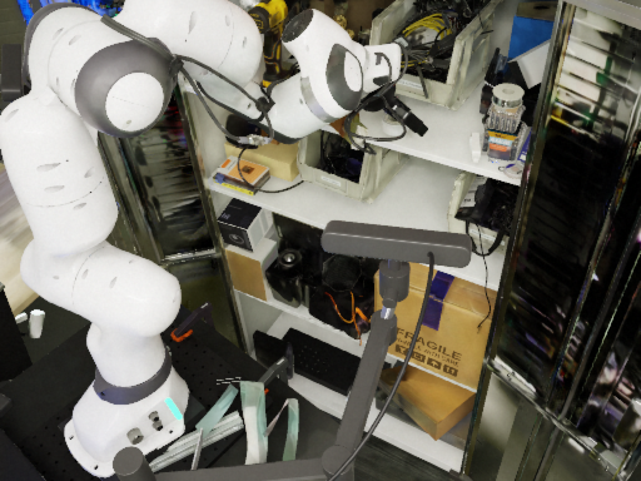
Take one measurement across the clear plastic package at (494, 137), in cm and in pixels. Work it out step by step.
True size ≈ 8.3 cm
Edges: (479, 134), (521, 142)
Size in the image = √((521 - 479)² + (142 - 134)²) = 43 px
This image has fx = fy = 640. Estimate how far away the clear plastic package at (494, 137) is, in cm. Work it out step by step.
Depth = focal length × true size / size in the image = 640 × 8.3 / 43 = 123.5 cm
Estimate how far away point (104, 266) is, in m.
0.891
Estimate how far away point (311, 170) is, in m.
1.697
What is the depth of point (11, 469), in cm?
107.1
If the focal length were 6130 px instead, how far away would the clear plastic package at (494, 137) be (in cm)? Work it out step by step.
Depth = focal length × true size / size in the image = 6130 × 8.3 / 43 = 1183.2 cm
